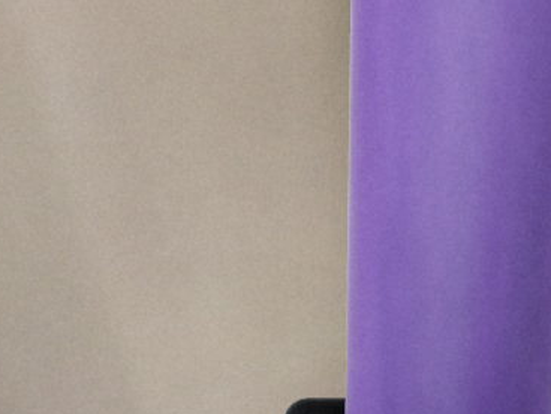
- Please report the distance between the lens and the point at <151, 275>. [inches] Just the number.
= 4.6
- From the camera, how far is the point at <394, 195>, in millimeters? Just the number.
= 59
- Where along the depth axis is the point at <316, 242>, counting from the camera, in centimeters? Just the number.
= 11.3
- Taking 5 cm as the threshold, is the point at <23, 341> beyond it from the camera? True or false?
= true
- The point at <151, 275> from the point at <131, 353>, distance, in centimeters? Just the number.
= 1.1
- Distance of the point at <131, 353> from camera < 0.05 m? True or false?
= false
